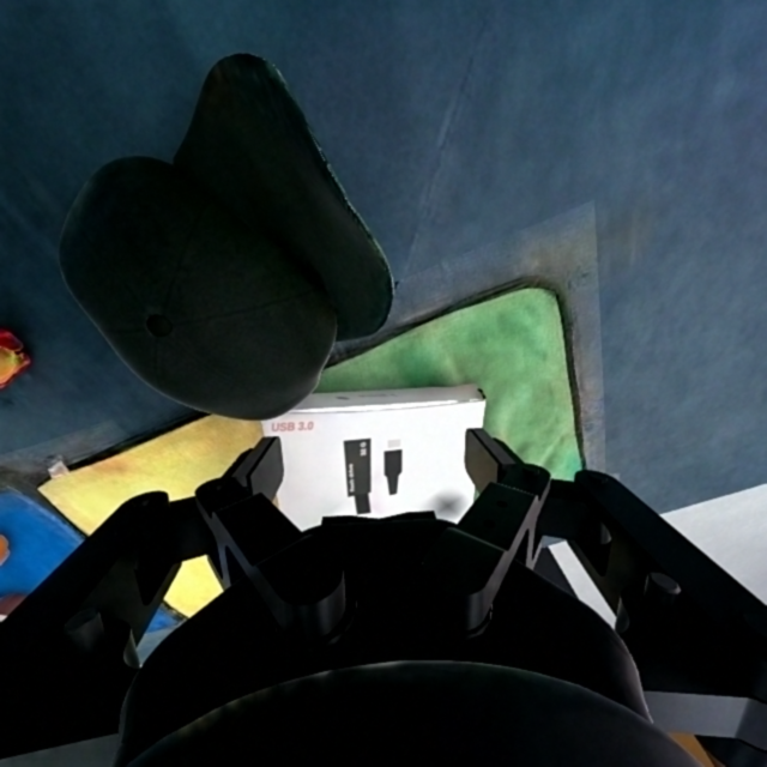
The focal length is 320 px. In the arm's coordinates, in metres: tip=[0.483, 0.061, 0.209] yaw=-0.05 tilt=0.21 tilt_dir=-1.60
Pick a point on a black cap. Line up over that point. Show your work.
Black cap: at (241, 330)
Spot straight below the gripper: (368, 343)
Offset right in the image ≈ -0.075 m
Offset up in the image ≈ 0.041 m
Image right, in the arm's axes = (cos(yaw), sin(yaw)) = (cos(-0.05), sin(-0.05)) = (0.999, -0.050)
Image up, in the arm's axes = (-sin(yaw), cos(yaw)) = (0.050, 0.999)
Move = offset right * image right + offset up * image up = -0.075 * (0.999, -0.050) + 0.041 * (0.050, 0.999) = (-0.073, 0.045) m
Target = tip + move = (0.483, 0.061) + (-0.073, 0.045) = (0.410, 0.106) m
Length of the move = sqrt((-0.073)^2 + 0.045^2) = 0.086 m
Already lined up (within 0.02 m)? 0.086 >= 0.02, so no
